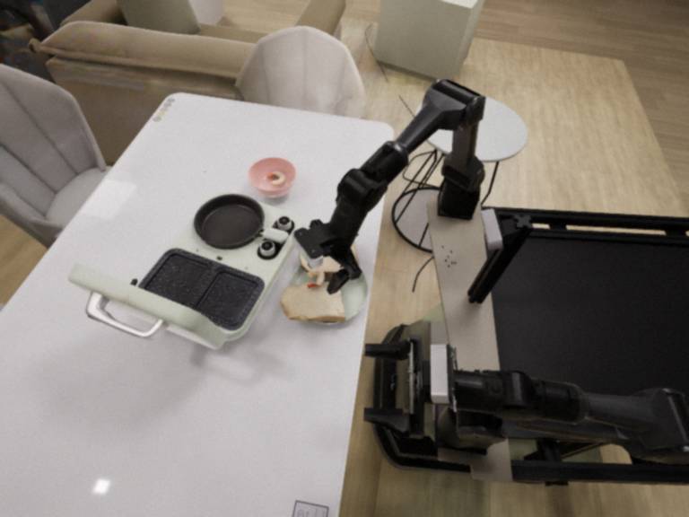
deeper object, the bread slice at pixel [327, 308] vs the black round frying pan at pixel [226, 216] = The black round frying pan.
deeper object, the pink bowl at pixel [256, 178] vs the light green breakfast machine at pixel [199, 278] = The pink bowl.
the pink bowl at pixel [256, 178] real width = 129 mm.
